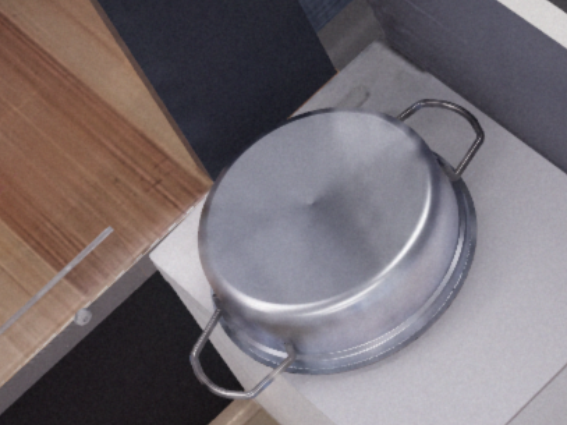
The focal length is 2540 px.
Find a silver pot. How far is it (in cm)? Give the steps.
Position in the image: (335, 188)
Edge pixels: (197, 240), (473, 258)
Size in pixels = sqrt((473 - 197)^2 + (258 - 240)^2) = 277 px
True size: about 9.6 cm
Distance = focal length * true size / size in pixels = 2540 * 9.6 / 277 = 88.0 cm
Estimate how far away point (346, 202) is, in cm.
87.2
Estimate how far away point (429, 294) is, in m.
0.870
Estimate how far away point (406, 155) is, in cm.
87.6
